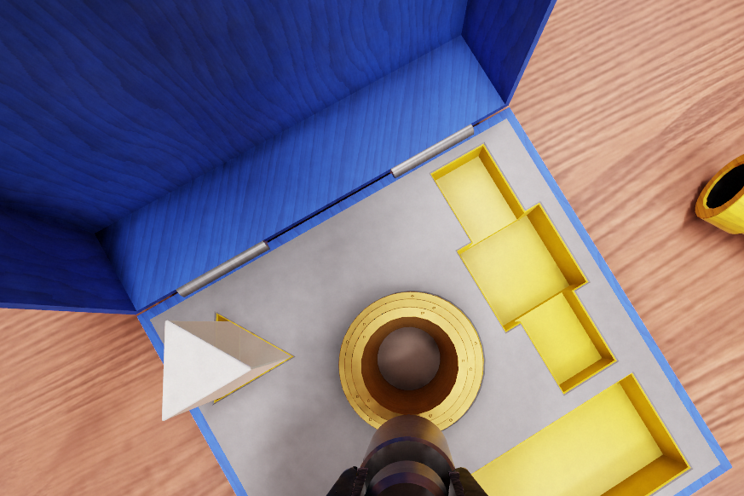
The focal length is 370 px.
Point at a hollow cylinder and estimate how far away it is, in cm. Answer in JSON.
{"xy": [395, 355], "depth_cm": 16.2}
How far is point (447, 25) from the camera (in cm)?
15.0
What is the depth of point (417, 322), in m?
0.149
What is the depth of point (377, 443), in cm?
9.3
